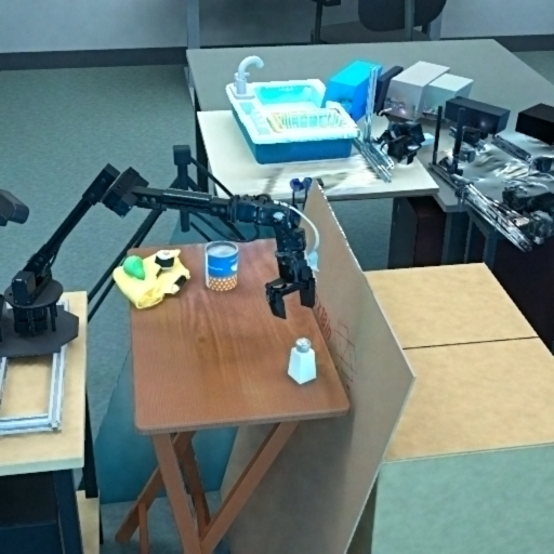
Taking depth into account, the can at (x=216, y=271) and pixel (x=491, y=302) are 0.54 m apart.
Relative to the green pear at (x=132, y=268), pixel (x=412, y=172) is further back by 0.46 m.
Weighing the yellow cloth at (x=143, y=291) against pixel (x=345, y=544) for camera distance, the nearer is pixel (x=345, y=544).
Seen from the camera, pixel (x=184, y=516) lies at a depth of 1.63 m.
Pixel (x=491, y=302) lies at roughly 1.78 m from the camera.
